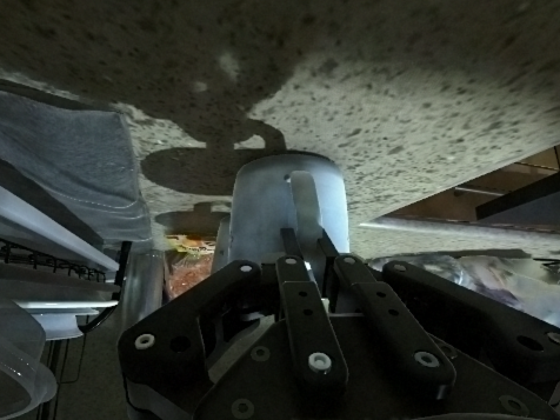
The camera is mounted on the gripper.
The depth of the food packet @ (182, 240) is 44.4 centimeters.
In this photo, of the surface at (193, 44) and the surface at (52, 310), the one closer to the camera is the surface at (193, 44).
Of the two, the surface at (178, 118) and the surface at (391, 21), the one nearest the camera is the surface at (391, 21).
